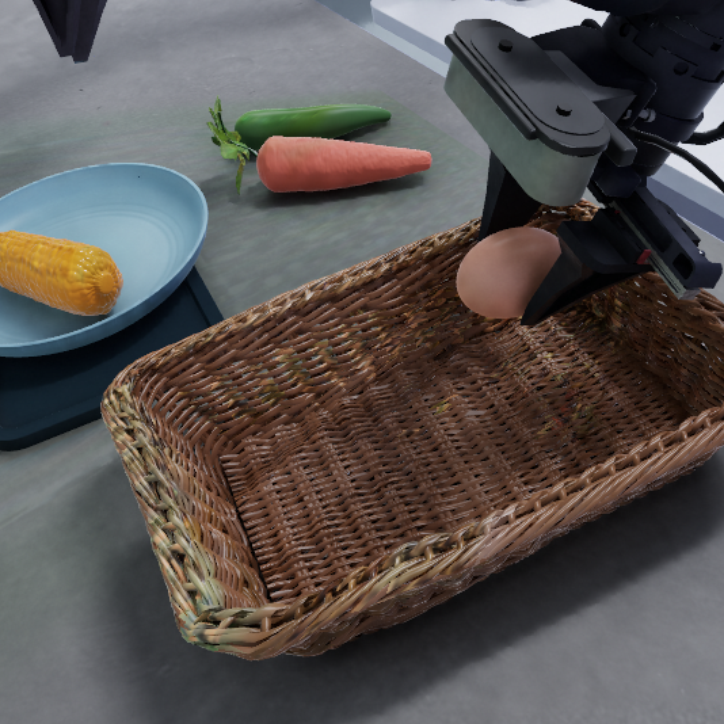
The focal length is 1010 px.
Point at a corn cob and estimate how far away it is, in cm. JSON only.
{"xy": [26, 274], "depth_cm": 64.3}
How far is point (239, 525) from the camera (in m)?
0.503
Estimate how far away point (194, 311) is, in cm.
65.6
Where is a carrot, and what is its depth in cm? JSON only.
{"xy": [353, 164], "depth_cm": 71.9}
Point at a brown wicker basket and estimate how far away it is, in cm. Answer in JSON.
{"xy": [412, 583], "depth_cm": 39.1}
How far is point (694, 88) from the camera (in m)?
0.419
